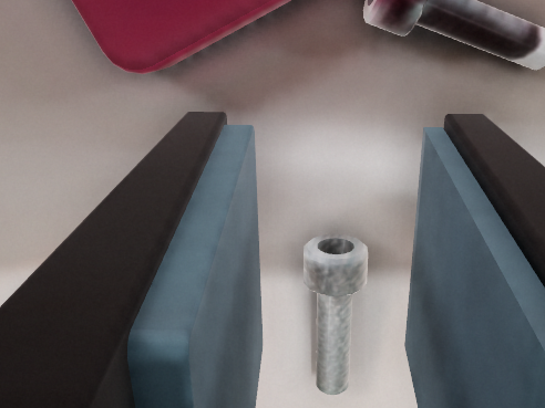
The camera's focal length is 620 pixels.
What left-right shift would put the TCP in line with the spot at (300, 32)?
Left by 0.4 centimetres.
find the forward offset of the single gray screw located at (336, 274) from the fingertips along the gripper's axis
1.4 centimetres.
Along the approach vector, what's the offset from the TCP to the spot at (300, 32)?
2.9 centimetres.
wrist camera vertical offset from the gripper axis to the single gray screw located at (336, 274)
Down by 1.2 centimetres.
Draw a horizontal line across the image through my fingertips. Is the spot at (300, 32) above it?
Yes.
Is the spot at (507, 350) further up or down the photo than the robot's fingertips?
Down.
